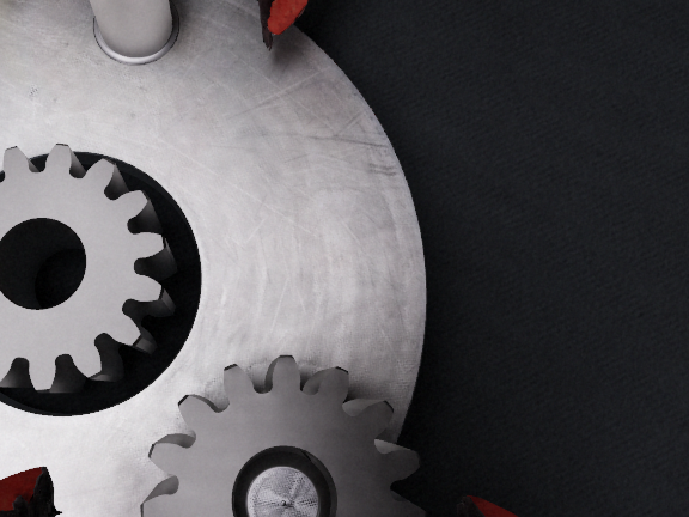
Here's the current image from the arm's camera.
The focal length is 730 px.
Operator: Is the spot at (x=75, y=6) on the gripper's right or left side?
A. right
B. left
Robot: B.
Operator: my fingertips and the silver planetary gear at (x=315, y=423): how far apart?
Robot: 17 mm
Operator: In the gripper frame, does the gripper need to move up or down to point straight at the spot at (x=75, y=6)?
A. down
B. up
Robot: B.
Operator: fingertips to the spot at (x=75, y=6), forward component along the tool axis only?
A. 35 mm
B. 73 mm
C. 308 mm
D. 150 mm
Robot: B.
